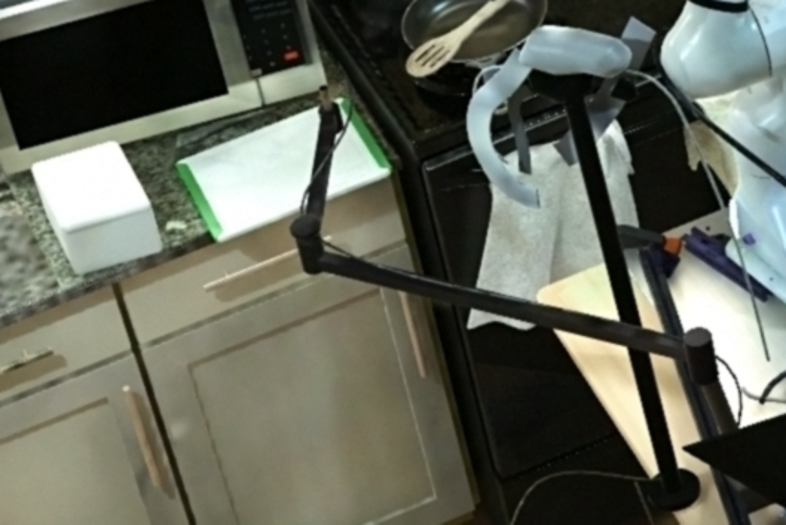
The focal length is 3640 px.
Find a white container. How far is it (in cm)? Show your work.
Pixel: (75, 200)
Edges: (78, 150), (116, 264)
Span in the image = √((116 − 78)² + (264 − 150)²) = 120 px
Real span ≈ 18.1 cm
Distance from the camera = focal length × real span / span in the image = 3640 × 18.1 / 120 = 549.0 cm
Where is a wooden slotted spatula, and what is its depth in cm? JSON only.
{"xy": [415, 70], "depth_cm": 522.8}
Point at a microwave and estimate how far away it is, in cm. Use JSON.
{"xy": [64, 36], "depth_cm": 526.6}
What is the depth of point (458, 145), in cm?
522.5
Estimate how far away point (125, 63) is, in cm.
531.2
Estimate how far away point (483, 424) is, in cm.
558.0
